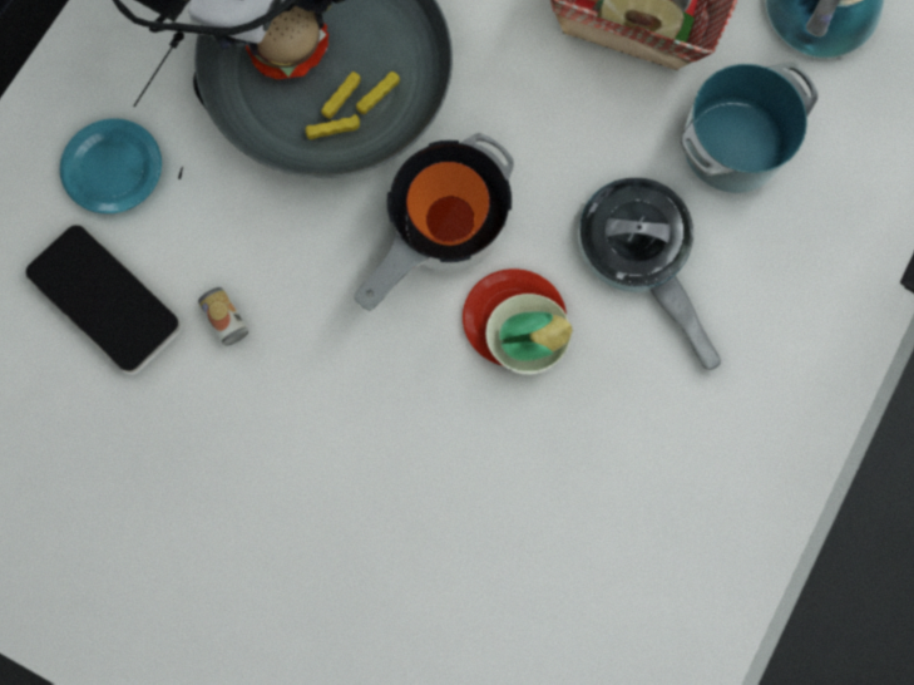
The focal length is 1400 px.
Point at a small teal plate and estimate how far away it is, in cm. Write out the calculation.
Position in the image: (126, 169)
Opposite edges: (74, 201), (146, 130)
Size in the image = sqrt((146 - 74)**2 + (201 - 130)**2) = 101 px
Physical size ~ 9.9 cm
Distance = focal length * physical size / size in the image = 1400 * 9.9 / 101 = 137.2 cm
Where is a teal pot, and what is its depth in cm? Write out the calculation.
Position in the image: (772, 108)
Opposite edges: (723, 191), (768, 66)
Size in the image = sqrt((768 - 723)**2 + (191 - 66)**2) = 133 px
Physical size ~ 13.1 cm
Distance = focal length * physical size / size in the image = 1400 * 13.1 / 133 = 137.9 cm
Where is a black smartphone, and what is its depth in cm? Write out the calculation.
Position in the image: (103, 318)
Opposite edges: (49, 245), (159, 352)
Size in the image = sqrt((159 - 49)**2 + (352 - 245)**2) = 153 px
Physical size ~ 15.1 cm
Distance = focal length * physical size / size in the image = 1400 * 15.1 / 153 = 138.2 cm
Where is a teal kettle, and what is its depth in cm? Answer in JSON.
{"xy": [819, 25], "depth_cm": 140.6}
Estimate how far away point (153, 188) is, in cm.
137.7
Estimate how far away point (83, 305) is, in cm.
133.8
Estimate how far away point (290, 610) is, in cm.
129.7
